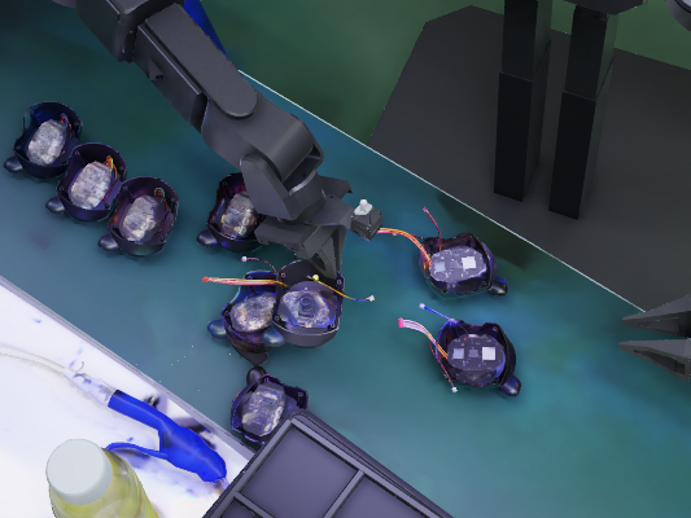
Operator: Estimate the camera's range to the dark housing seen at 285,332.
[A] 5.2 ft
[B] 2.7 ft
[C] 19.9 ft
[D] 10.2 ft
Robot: A
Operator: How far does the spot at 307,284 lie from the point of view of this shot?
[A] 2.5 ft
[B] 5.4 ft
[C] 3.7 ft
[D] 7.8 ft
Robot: B
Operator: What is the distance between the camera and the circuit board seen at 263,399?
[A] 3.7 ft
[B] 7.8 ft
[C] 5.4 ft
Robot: C
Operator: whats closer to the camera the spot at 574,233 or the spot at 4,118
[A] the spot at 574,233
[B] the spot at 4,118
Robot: B
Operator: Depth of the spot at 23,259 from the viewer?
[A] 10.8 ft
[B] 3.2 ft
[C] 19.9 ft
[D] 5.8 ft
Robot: D
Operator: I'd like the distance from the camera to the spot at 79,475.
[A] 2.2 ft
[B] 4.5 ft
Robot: B
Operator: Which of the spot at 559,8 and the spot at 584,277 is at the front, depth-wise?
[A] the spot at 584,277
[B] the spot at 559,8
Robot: A
